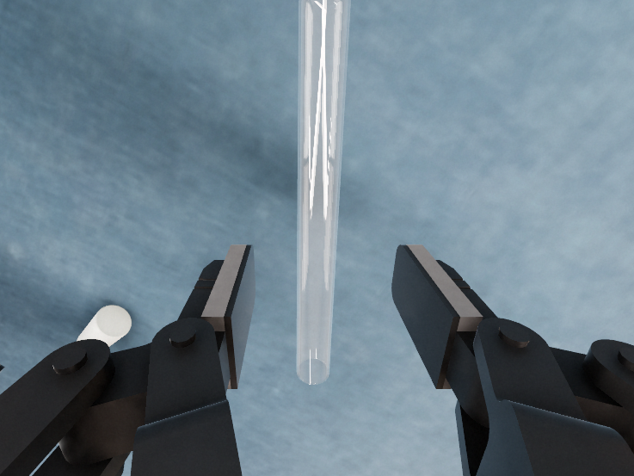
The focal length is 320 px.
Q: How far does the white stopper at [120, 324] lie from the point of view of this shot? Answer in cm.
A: 17.4 centimeters
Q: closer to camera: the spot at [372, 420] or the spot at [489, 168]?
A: The spot at [489, 168]
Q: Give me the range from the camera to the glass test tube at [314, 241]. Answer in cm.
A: 14.8 centimeters
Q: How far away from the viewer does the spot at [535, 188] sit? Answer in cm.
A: 16.6 centimeters
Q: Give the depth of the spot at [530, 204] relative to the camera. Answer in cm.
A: 16.9 centimeters
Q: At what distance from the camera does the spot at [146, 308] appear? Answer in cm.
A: 18.2 centimeters
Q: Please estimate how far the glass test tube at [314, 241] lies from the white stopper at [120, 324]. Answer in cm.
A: 12.1 centimeters
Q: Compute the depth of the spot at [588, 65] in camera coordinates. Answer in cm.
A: 14.1 centimeters
